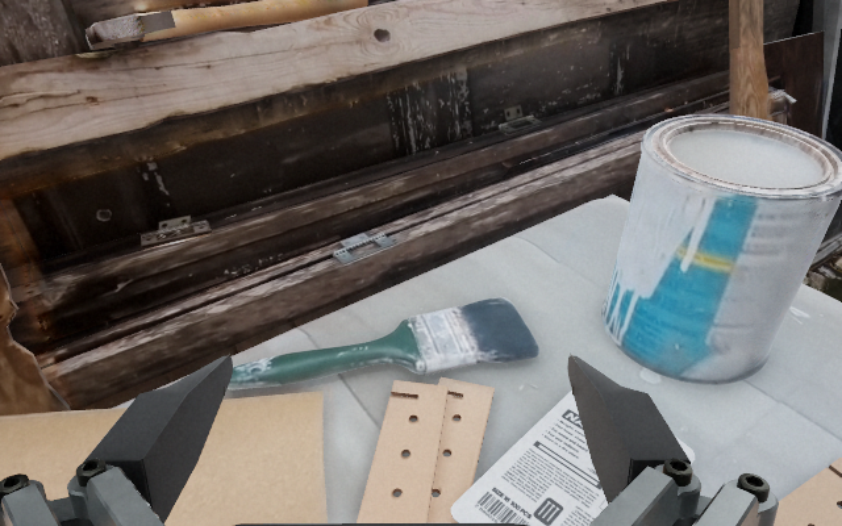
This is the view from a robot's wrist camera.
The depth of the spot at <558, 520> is 28 centimeters.
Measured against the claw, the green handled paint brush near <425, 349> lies right.
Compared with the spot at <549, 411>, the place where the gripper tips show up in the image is higher.
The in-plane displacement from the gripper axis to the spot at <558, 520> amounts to 7 centimeters right and 12 centimeters down.
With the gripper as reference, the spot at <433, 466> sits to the right.
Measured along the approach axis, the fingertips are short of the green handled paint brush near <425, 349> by 16 centimeters.
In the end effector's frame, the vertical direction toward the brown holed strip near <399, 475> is down.
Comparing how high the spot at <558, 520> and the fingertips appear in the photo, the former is lower.
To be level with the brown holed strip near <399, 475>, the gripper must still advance 8 centimeters.
